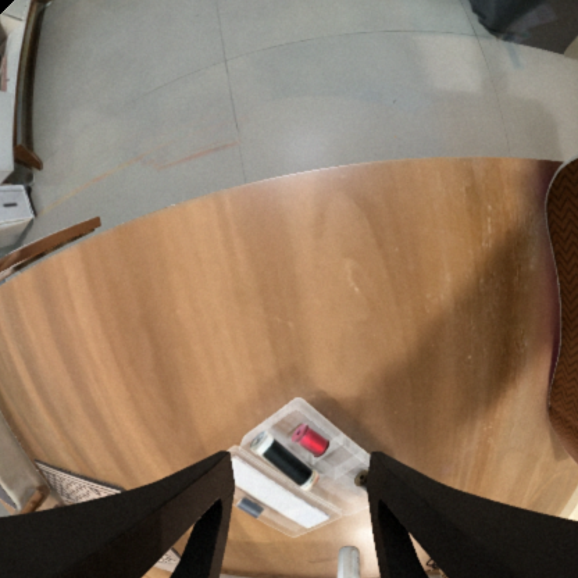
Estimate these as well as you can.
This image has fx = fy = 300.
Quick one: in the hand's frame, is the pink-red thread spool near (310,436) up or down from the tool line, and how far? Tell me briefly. Move 64 mm down.
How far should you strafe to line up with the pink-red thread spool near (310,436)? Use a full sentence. Compared with the fingertips, the pink-red thread spool near (310,436) sits off to the side by 5 mm to the right.
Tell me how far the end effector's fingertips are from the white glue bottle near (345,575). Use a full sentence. The gap from the gripper tips to the white glue bottle near (345,575) is around 293 mm.
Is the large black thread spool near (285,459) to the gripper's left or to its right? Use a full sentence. Measured against the claw, the large black thread spool near (285,459) lies left.
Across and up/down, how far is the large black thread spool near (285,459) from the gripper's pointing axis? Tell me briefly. You'd move 14 mm to the left and 87 mm down.
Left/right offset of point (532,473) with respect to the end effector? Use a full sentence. Relative to the jaws, the side-to-side position of point (532,473) is 252 mm to the right.
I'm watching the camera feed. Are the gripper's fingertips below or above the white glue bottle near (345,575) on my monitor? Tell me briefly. The gripper's fingertips appear above the white glue bottle near (345,575) in the camera image.
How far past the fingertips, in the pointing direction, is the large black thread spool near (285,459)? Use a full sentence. For the fingertips to be even with the large black thread spool near (285,459), the arm must advance 120 mm.
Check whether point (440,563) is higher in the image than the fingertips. No.
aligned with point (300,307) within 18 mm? No.
